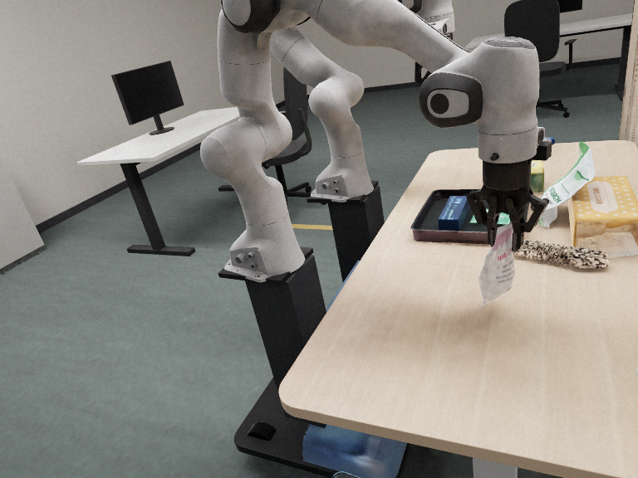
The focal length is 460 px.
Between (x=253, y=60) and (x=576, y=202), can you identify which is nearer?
(x=253, y=60)

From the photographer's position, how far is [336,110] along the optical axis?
4.572 feet

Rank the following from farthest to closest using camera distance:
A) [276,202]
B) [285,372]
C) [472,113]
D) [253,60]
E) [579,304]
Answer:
[285,372] → [276,202] → [253,60] → [579,304] → [472,113]

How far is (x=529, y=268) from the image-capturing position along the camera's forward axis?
101.8 centimetres

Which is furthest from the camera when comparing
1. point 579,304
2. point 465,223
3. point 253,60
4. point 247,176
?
point 465,223

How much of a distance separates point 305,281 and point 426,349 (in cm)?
45.8

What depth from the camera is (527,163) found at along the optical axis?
73.1 cm

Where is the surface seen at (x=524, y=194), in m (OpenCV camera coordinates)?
(0.335, -0.072, 0.755)

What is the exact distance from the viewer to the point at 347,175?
60.23 inches

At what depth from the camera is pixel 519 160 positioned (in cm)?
71.6

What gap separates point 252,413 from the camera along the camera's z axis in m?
1.68

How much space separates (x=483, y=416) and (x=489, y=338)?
0.592 ft

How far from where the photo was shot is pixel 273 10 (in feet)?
2.64

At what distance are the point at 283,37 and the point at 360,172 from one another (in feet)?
1.58

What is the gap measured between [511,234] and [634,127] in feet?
3.75

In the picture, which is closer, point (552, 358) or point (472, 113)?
point (472, 113)

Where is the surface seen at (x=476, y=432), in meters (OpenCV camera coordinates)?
(0.229, 0.282, 0.672)

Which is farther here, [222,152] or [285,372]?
[285,372]

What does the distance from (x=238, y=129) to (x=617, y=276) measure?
2.792ft

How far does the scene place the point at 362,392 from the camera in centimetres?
78.3

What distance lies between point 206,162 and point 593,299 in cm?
83.3

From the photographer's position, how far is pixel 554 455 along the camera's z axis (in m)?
0.62

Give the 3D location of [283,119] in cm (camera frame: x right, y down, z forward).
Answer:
(-8.5, -28.6, 111.0)
